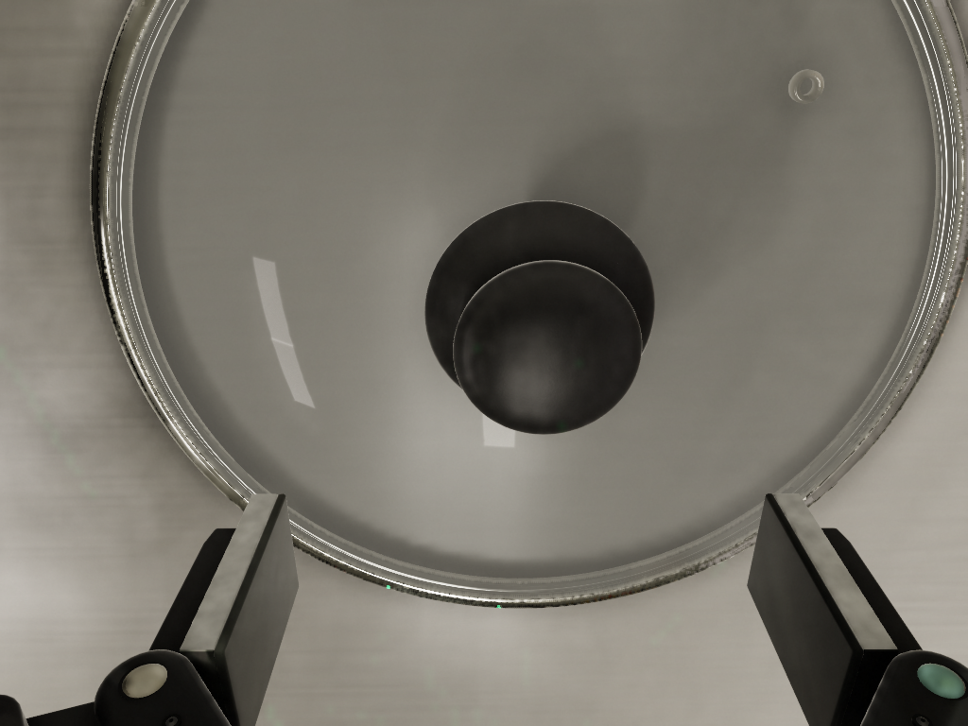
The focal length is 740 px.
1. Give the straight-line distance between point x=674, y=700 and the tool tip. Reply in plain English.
It's 0.198 m.
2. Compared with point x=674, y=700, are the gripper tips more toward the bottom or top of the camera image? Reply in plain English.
The gripper tips are nearer the top of the camera image than point x=674, y=700.
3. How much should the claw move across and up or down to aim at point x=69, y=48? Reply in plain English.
Just 0.114 m to the left and 0.078 m up.
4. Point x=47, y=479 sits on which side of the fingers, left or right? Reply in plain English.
Going by the photo, left.
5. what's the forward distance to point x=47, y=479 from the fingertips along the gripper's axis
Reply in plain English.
0.083 m or so.
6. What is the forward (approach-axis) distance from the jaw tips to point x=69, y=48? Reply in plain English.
Approx. 0.083 m.
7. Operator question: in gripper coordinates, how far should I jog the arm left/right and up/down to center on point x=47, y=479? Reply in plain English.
The sideways and vertical offset from the gripper's axis to point x=47, y=479 is 0.154 m to the left and 0.055 m down.
